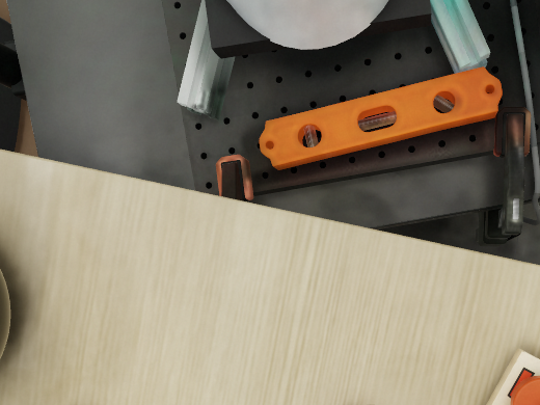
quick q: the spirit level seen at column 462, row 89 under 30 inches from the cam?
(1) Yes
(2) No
1
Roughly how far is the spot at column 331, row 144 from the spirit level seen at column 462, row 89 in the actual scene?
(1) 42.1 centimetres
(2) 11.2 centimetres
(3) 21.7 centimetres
2
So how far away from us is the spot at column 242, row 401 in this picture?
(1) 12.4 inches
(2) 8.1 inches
1
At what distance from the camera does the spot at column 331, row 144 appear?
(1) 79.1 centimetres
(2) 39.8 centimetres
2
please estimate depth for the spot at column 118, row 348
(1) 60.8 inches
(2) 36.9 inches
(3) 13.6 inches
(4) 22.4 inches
3
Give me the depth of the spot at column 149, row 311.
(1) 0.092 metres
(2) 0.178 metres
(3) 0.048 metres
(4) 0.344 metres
4
